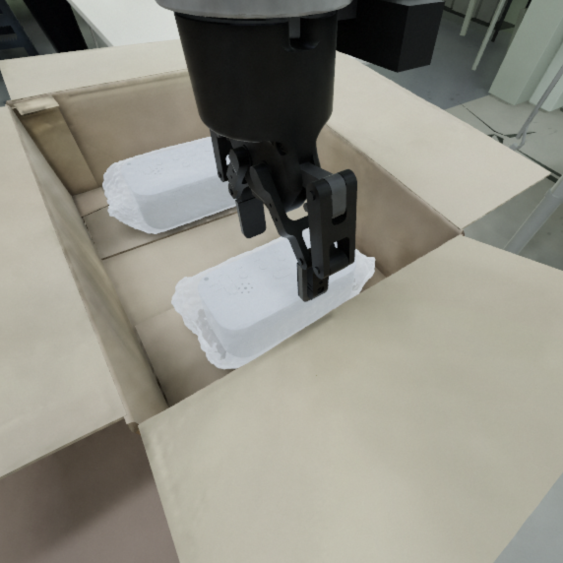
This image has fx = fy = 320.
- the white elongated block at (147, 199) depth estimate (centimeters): 34
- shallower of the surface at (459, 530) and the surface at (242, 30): surface at (459, 530)
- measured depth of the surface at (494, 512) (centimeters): 9
